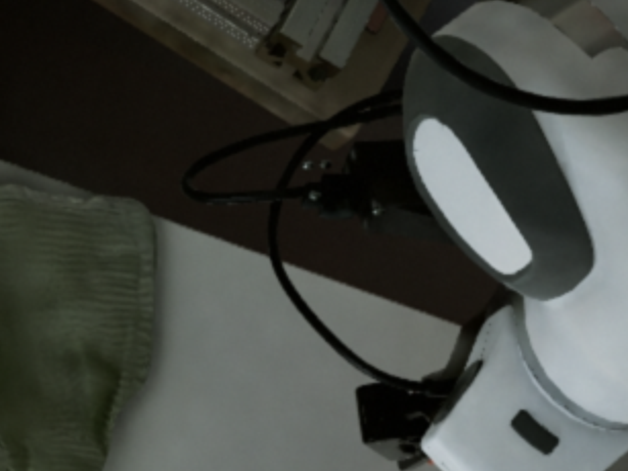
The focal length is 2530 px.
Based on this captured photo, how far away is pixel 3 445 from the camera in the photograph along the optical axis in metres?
1.205

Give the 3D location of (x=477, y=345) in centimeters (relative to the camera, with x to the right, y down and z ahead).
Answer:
(6.8, 4.5, 105.3)

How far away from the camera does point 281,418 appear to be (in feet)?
4.251

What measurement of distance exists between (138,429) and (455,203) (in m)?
0.338

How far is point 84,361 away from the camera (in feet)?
4.095

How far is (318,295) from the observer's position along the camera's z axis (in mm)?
1325

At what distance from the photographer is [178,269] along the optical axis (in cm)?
130.1

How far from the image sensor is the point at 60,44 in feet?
7.061

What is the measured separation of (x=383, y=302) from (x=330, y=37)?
0.141 meters

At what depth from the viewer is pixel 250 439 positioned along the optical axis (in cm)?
128.6

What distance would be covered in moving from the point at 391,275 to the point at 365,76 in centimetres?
83.2

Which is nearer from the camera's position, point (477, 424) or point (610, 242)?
point (610, 242)

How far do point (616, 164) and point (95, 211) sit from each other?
41.6 centimetres

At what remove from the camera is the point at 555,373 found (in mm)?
1011

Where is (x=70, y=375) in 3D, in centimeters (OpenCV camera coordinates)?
(-12.0, 6.9, 124.9)

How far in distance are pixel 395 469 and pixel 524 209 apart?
388 millimetres

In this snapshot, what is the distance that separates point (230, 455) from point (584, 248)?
1.233 feet

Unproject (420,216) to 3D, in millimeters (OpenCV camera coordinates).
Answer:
(45, -8, 1069)

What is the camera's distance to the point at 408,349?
4.379 ft
